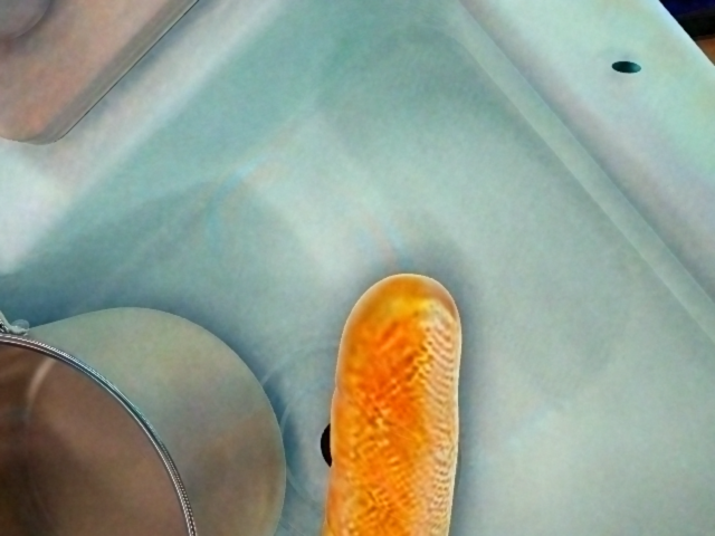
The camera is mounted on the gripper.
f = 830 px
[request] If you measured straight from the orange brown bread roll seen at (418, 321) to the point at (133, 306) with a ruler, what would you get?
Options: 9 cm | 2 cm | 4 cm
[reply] 9 cm
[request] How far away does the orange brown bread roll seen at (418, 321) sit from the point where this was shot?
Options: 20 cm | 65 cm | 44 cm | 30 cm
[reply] 20 cm
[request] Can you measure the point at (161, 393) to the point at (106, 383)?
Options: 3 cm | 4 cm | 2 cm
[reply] 2 cm
